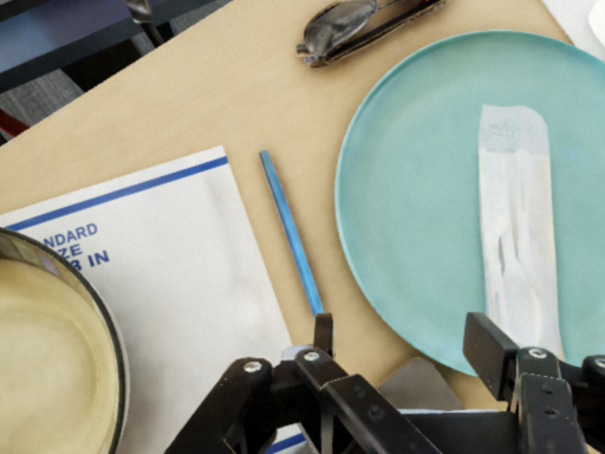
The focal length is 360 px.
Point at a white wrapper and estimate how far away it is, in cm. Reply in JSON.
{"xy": [516, 270], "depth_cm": 25.9}
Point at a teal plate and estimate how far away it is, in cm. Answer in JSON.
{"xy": [598, 201], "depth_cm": 28.3}
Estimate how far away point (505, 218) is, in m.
0.270
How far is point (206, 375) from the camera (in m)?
0.257
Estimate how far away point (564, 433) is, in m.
0.079
